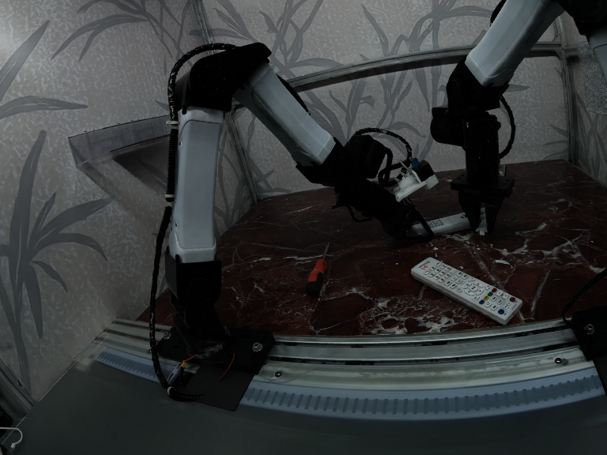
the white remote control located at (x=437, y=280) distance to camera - 0.431m
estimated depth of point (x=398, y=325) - 0.399m
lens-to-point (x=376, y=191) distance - 0.548m
